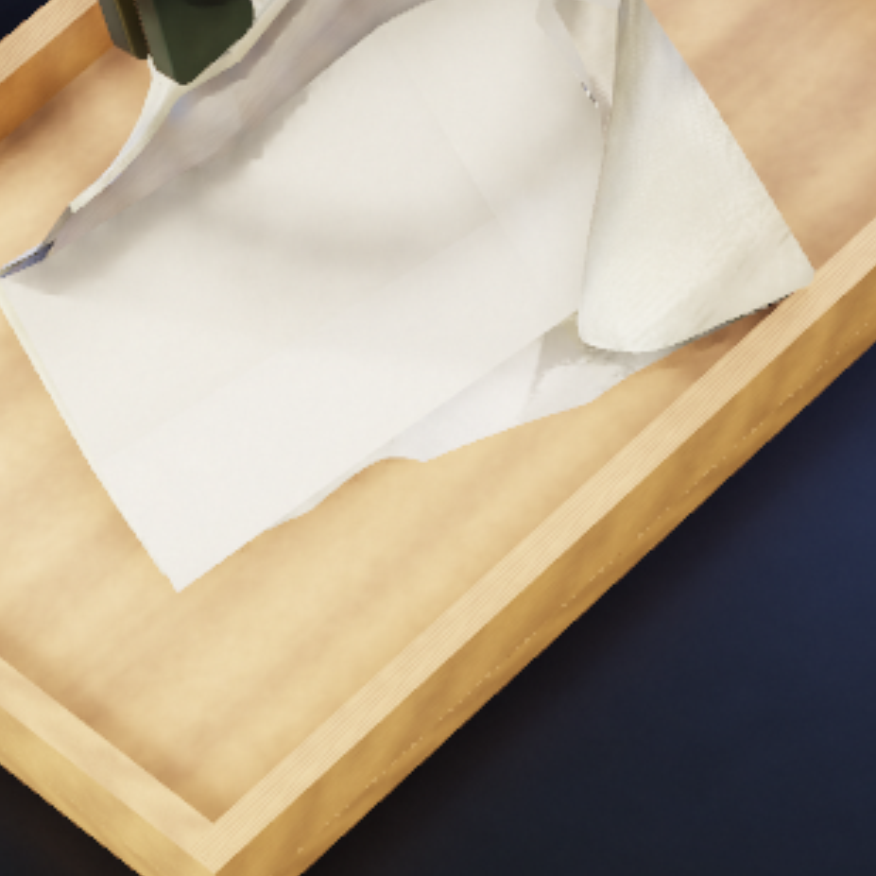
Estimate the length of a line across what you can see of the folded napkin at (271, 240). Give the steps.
Physical size ≈ 14.6 cm
Opposite edges: (25, 354), (680, 54)
Apparent size = √((680 - 25)² + (354 - 54)²) = 720 px
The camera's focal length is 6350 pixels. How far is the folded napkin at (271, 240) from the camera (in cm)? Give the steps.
Depth = focal length × physical size / apparent size = 6350 × 14.6 / 720 = 128.8 cm
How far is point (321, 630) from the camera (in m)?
1.268
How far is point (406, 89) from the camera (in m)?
1.294
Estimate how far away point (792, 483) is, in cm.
128.6
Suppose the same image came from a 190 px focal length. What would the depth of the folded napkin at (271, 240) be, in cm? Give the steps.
Depth = focal length × physical size / apparent size = 190 × 14.6 / 720 = 3.9 cm
